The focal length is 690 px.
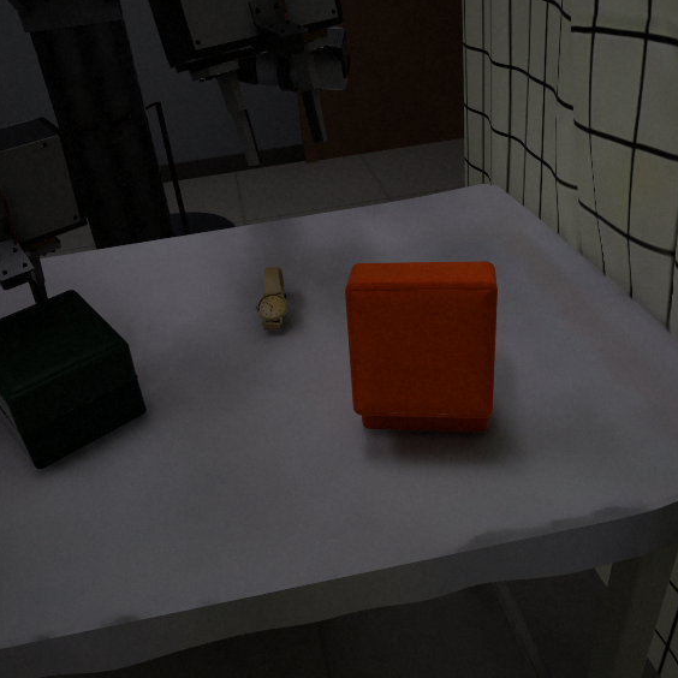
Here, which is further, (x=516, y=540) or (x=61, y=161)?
(x=61, y=161)

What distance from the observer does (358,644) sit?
3.963 ft

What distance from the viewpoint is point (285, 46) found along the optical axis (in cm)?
54.0

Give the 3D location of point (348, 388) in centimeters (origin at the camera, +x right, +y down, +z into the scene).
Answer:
(0.8, 4.5, 61.6)

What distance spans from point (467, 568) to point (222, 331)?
358 millimetres

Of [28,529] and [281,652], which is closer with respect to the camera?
[28,529]

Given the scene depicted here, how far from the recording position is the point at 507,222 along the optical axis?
84.3 centimetres

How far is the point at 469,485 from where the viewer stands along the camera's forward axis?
0.510 meters

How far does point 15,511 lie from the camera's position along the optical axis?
525mm

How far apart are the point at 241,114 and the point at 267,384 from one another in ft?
0.777

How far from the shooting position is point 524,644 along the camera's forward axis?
0.985m

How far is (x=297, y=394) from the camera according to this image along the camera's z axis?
2.018 ft

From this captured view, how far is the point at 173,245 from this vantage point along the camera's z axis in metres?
0.896

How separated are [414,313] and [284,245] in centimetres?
43.2

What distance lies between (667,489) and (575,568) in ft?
0.279

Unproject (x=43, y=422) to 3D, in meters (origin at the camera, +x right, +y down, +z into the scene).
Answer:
(-0.235, 0.067, 0.542)

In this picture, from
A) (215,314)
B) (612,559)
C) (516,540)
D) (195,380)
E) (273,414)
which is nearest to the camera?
(516,540)
